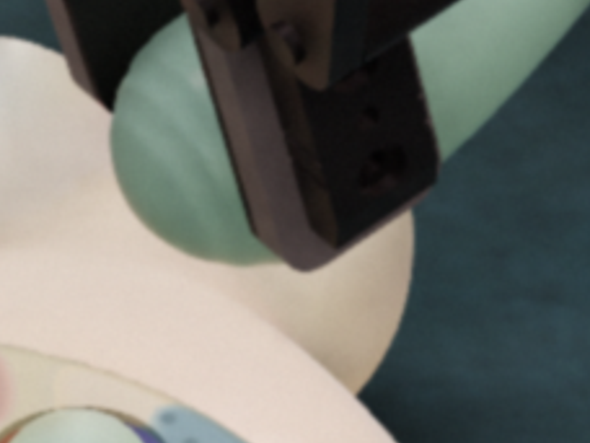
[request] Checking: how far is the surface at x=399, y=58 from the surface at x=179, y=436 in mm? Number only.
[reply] 140
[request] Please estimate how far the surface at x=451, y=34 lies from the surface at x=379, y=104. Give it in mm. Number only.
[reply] 29
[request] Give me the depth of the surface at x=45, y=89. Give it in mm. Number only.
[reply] 745
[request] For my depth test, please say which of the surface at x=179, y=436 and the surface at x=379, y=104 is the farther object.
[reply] surface at x=179, y=436
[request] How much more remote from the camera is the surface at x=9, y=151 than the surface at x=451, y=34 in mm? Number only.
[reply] 152
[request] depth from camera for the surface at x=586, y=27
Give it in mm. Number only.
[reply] 850
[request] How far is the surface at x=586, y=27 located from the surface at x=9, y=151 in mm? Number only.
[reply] 140
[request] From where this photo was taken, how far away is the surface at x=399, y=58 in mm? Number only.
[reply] 563
